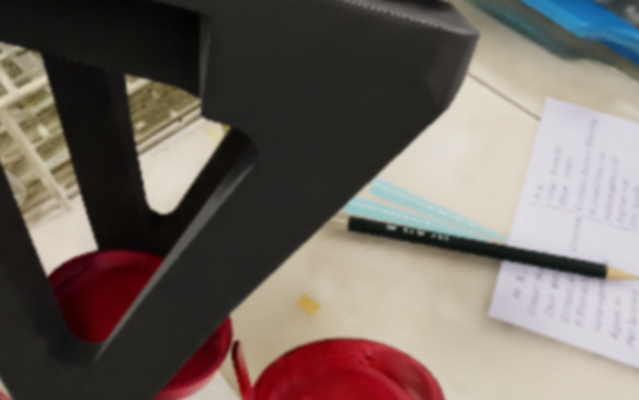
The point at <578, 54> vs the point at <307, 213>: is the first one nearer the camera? No.
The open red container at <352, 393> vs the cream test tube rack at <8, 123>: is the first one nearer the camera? Yes.
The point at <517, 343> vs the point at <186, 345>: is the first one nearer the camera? No.
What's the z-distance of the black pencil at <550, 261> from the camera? 27.8 cm.
